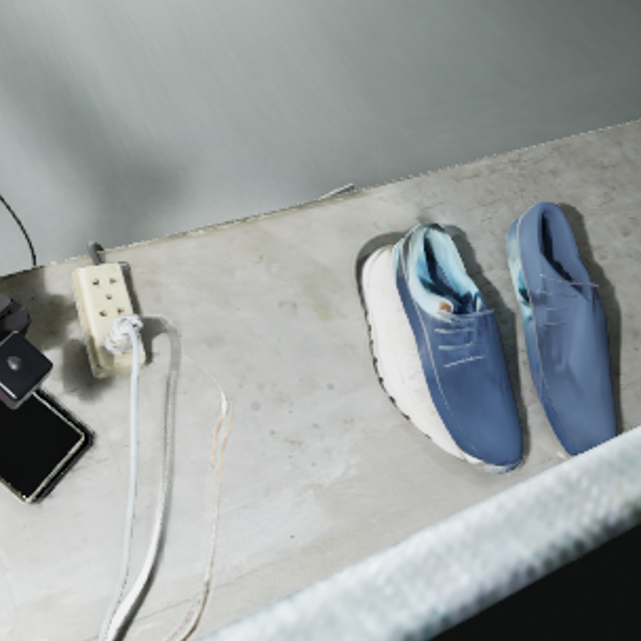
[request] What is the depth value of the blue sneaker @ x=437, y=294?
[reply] 90.3 cm
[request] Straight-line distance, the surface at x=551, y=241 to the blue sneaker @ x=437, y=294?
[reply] 22.5 cm
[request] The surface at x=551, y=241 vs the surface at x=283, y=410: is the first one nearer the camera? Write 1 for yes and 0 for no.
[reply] 0
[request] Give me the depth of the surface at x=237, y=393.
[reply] 83.9 cm
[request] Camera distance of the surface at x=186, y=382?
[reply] 82.5 cm
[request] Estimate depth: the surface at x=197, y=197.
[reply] 165.1 cm
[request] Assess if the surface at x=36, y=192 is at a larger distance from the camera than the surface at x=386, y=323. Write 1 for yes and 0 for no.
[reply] 1
